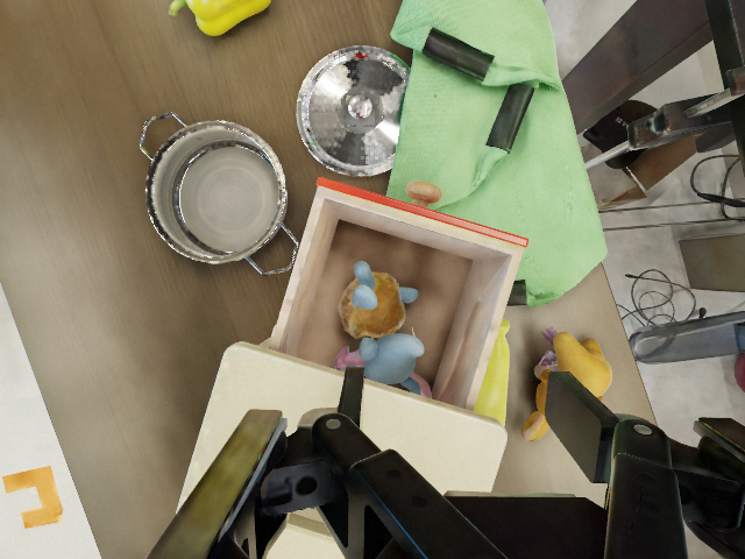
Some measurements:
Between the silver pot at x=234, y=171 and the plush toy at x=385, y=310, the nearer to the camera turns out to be the plush toy.
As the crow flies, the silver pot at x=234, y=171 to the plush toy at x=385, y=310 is 0.16m.
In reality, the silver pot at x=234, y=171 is 0.10m wide.
